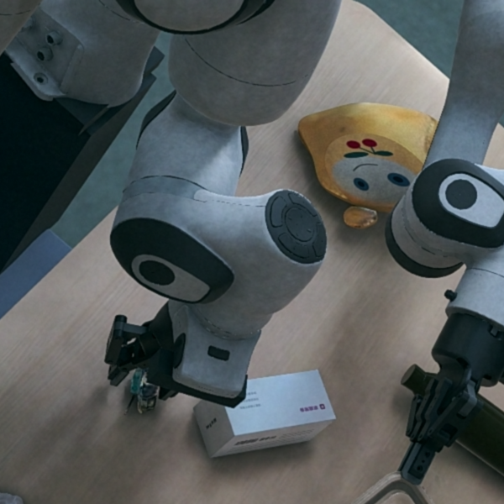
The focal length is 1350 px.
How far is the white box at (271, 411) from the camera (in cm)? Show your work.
Physical span ≈ 14.4 cm
Endpoints: (198, 424), (329, 401)
Apparent span = √((329 − 198)² + (424 − 401)²) = 133 px
Distance = focal length × physical span / apparent span = 1350 × 14.4 / 133 = 146.2 cm
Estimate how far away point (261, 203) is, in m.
1.148
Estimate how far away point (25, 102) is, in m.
1.582
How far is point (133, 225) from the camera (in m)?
1.135
